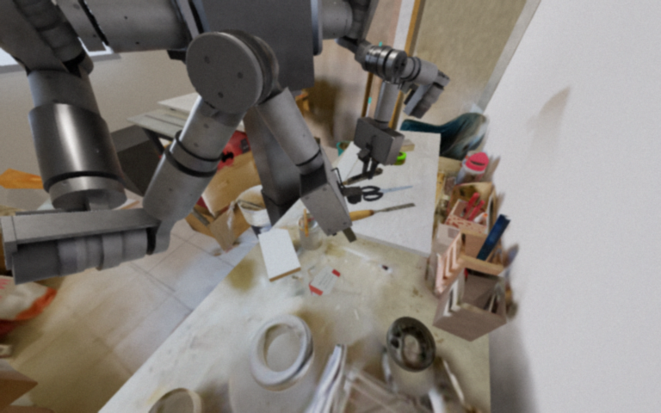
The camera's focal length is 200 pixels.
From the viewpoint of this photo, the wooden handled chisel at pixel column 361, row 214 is 59.5 cm away.
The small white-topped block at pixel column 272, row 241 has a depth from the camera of 59.0 cm.
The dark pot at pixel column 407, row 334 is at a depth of 38.7 cm.
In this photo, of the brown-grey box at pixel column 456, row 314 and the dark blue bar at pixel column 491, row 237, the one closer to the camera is the brown-grey box.
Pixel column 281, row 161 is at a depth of 71.4 cm.
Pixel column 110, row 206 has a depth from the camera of 33.2 cm.
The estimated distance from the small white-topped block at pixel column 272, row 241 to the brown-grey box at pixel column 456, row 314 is 47.3 cm.
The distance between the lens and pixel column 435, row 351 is 38.0 cm.
